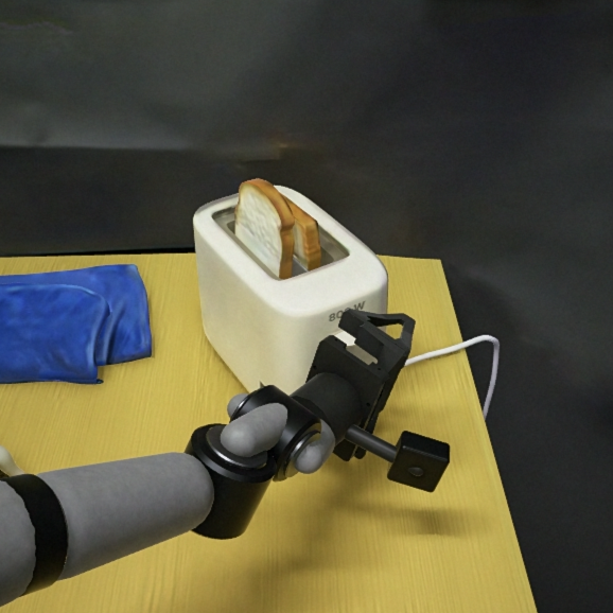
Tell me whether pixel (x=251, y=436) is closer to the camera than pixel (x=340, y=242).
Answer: yes
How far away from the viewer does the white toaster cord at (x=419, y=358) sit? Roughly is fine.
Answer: 92 cm or so.
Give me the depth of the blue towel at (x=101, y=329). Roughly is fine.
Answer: It's 92 cm away.
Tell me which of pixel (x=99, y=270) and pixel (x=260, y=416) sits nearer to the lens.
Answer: pixel (x=260, y=416)
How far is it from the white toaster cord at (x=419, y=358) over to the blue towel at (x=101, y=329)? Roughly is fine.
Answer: roughly 36 cm
